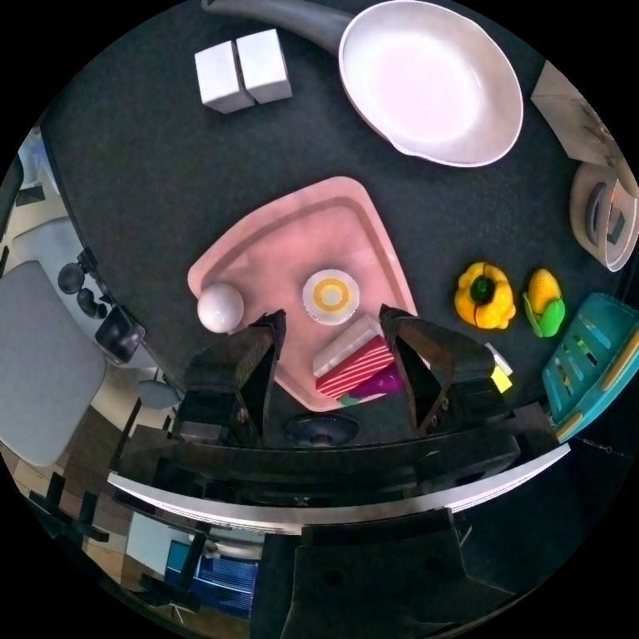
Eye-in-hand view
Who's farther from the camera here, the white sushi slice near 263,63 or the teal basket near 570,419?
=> The teal basket.
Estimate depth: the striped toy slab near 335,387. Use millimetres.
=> 204 mm.
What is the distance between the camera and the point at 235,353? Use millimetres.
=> 82 mm.
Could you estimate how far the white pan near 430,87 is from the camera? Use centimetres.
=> 9.0 cm.
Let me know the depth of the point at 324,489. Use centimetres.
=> 6.9 cm.
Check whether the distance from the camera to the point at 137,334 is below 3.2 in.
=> Nope.
